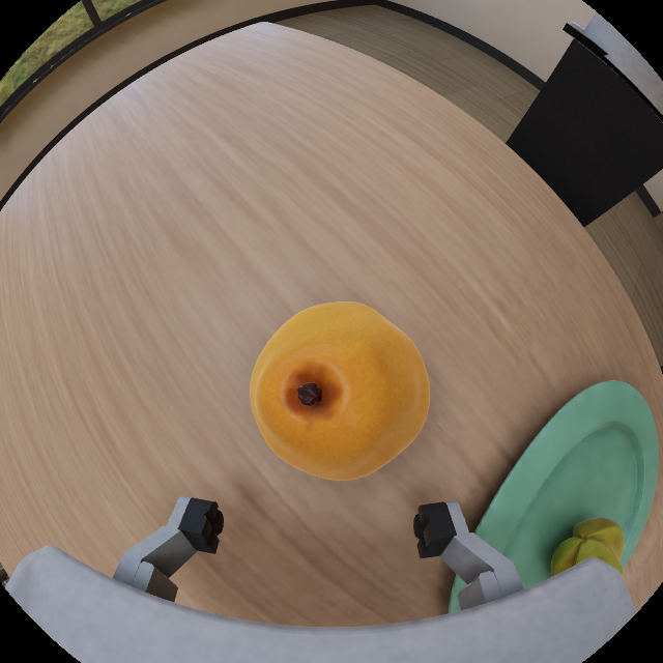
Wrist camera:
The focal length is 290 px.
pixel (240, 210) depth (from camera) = 16.5 cm.
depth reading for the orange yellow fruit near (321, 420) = 6.6 cm.
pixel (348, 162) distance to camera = 17.4 cm.
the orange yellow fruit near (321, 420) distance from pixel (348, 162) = 17.6 cm.
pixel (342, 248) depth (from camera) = 16.1 cm.
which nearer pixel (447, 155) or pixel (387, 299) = Pixel (387, 299).
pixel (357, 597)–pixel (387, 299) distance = 18.3 cm.
